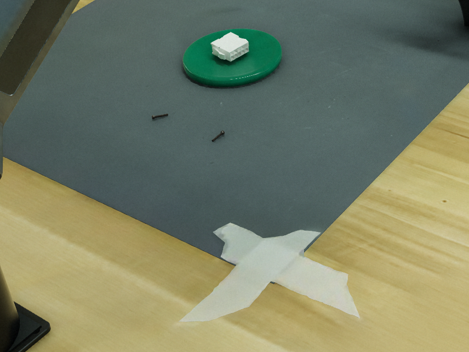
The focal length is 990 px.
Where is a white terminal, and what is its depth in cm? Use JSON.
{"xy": [234, 44], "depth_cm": 87.3}
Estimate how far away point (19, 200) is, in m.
0.745
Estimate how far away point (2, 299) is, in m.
0.604
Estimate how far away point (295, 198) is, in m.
0.726
